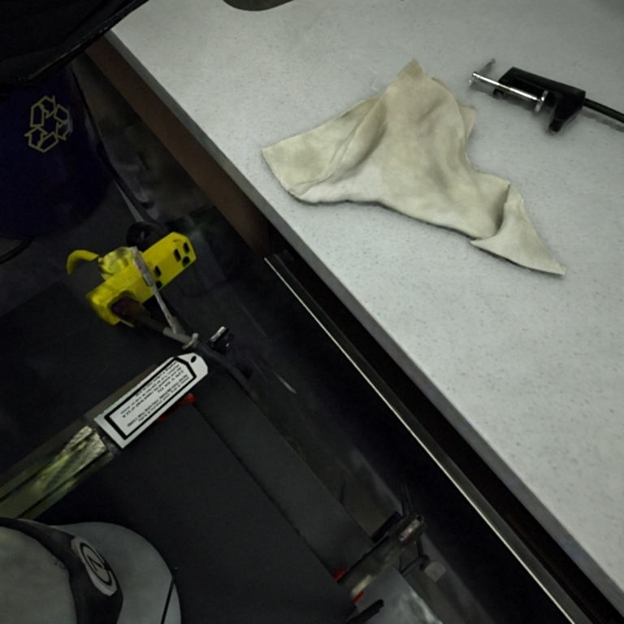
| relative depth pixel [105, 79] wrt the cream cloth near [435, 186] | 72.5 centimetres |
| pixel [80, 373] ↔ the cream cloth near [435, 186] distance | 38.0 centimetres |
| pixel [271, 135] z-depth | 52.8 centimetres |
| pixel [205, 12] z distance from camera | 63.4 centimetres |
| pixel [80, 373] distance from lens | 45.2 centimetres |
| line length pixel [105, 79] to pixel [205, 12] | 70.5 centimetres |
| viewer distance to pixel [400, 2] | 66.3 centimetres |
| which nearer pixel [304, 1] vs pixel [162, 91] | Pixel [162, 91] |
